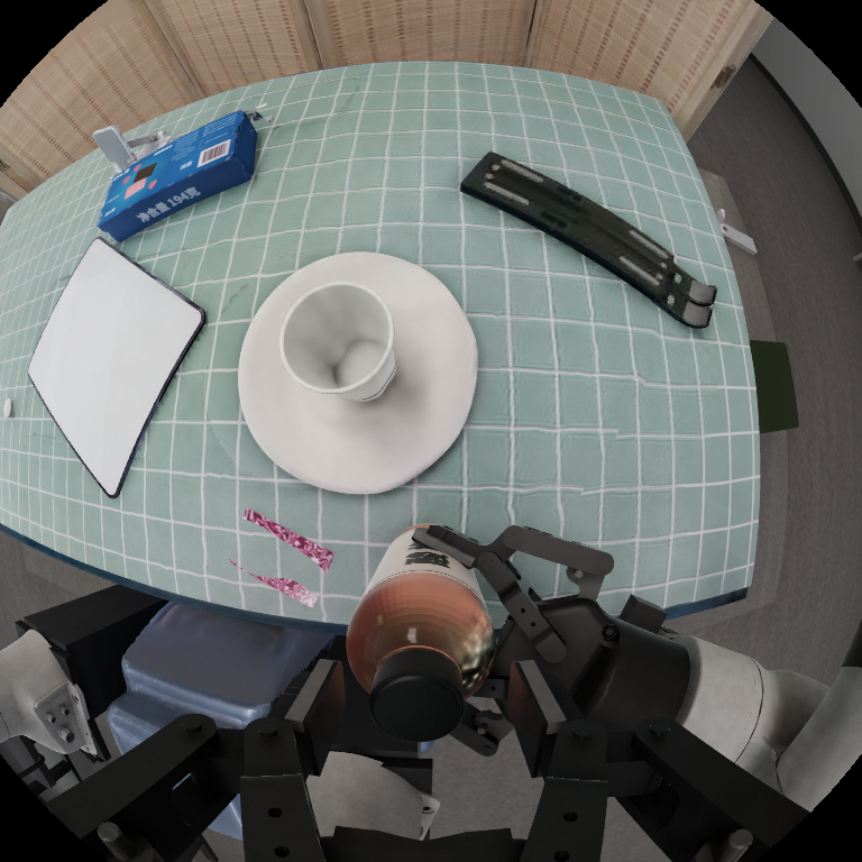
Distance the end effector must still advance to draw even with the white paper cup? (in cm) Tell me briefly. About 15.9 cm.
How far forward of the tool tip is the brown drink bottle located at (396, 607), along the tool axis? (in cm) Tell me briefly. 2.2 cm ahead.
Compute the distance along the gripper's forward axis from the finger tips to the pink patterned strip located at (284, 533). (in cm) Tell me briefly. Roughly 18.0 cm.
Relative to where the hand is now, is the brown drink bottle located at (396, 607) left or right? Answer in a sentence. I'm going with left.
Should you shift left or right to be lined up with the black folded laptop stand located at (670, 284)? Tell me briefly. The black folded laptop stand located at (670, 284)? right.
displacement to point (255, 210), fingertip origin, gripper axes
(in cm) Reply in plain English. Looks like 18.0 cm to the left, 32.9 cm up and 18.0 cm forward.
